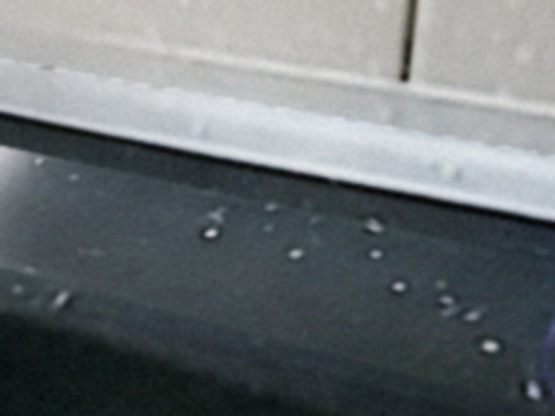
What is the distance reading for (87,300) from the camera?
32.1cm

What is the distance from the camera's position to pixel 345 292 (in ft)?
1.07

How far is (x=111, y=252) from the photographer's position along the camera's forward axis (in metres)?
0.34

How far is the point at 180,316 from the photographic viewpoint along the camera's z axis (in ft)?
1.03

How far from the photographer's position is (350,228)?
13.83 inches

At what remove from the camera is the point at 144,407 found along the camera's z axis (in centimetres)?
32.3

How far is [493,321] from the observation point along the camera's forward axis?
31.6 cm

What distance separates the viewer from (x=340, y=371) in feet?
0.98

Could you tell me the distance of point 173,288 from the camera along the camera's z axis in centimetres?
32.6
